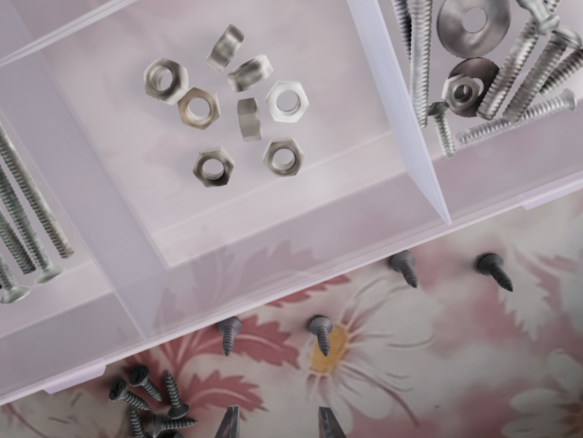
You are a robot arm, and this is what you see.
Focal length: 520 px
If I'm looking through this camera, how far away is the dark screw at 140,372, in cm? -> ~17.7 cm
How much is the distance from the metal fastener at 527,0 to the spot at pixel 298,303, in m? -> ~0.107 m
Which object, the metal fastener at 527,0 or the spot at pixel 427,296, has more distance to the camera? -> the spot at pixel 427,296
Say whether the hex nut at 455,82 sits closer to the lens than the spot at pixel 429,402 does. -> yes
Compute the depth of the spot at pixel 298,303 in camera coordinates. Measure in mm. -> ~173 mm
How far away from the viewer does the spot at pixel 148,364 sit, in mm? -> ~180 mm
